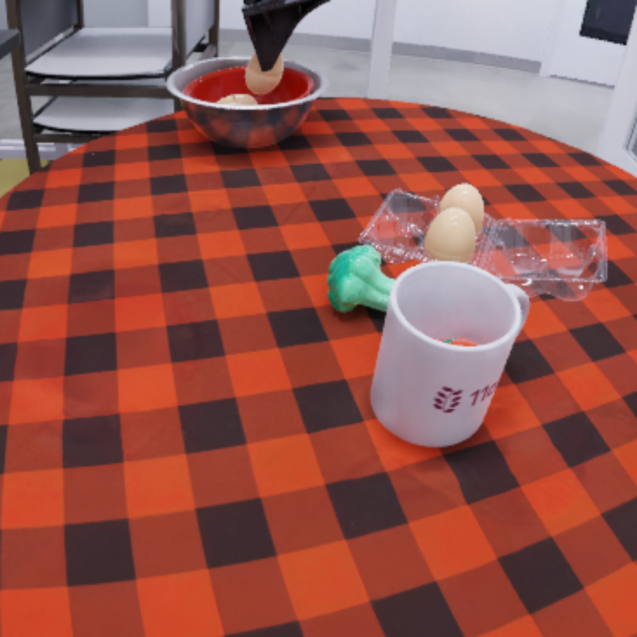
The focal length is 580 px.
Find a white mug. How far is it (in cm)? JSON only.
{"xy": [409, 394], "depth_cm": 34.0}
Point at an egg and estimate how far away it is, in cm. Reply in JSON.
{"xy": [451, 223], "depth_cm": 48.2}
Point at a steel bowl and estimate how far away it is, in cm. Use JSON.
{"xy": [235, 133], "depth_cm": 64.4}
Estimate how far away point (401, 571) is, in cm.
29.0
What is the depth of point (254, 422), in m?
0.368
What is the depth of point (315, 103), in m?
0.836
